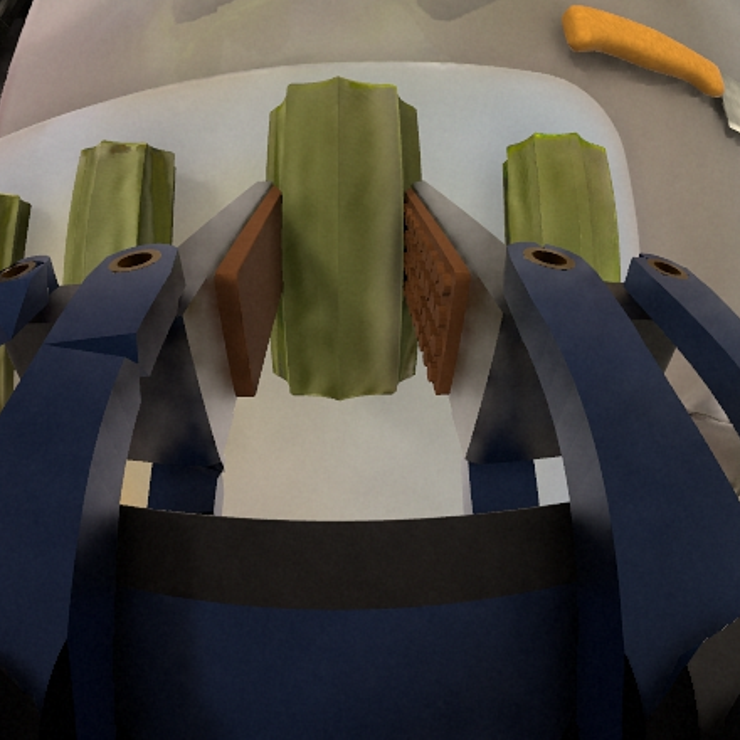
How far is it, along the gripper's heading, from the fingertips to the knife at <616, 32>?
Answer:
108 millimetres
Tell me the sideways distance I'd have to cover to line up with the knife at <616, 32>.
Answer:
right 145 millimetres
